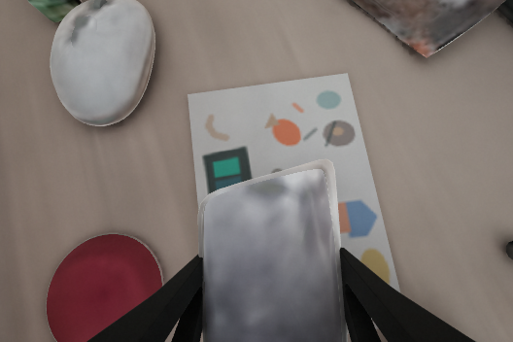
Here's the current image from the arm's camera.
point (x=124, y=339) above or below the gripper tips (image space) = below
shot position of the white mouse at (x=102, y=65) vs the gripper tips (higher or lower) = higher
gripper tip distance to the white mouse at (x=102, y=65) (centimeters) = 19.6
